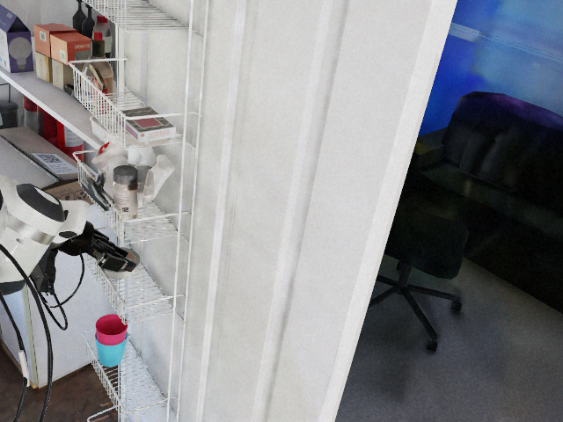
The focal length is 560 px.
Prompt: i need the depth for the desk chair at <407, 239>
[1] 2.69 metres [2] 1.65 metres [3] 4.37 metres
Response: 1

Prompt: What distance separates the desk chair at <407, 239> from the pink cup at <109, 330>?
[1] 1.66 metres [2] 0.84 metres
Response: 1

Prompt: Compute the depth of the red box at <56, 28> in camera coordinates.
[1] 3.19 metres [2] 10.81 metres [3] 1.74 metres [4] 5.88 metres
Response: 3

Prompt: Give the depth of the light bulb box at <12, 42> relative to the camera.
[1] 1.77 metres [2] 0.43 metres [3] 0.88 metres
Response: 1

Prompt: Work out how far the red box at <56, 28> is from the light bulb box at <12, 42>.
[1] 0.16 metres [2] 0.10 metres
Response: 1

Prompt: The spot at pixel <51, 418> is further than the pink cup at <109, 330> by how much?
[1] 1.36 metres [2] 0.71 metres
Response: 2

Prompt: Let me know the depth of the spot at pixel <334, 366>.
[1] 0.50 metres [2] 1.17 metres [3] 0.76 metres [4] 0.32 metres
Response: 3

